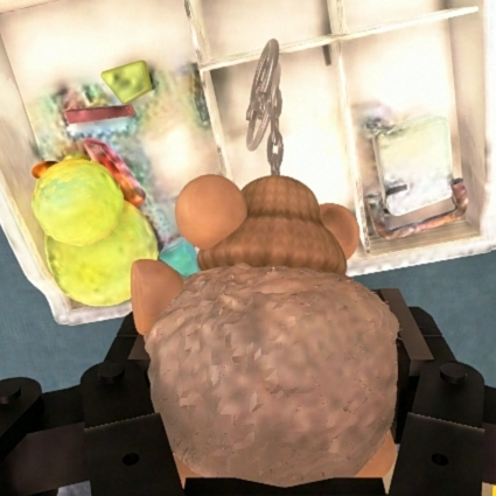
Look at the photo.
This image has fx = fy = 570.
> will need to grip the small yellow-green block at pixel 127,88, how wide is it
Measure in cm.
1.8
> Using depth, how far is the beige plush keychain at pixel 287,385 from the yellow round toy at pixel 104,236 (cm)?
15.9
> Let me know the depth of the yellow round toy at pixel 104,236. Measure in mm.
246
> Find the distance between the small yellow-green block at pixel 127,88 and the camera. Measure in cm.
25.9
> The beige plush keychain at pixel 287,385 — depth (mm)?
109
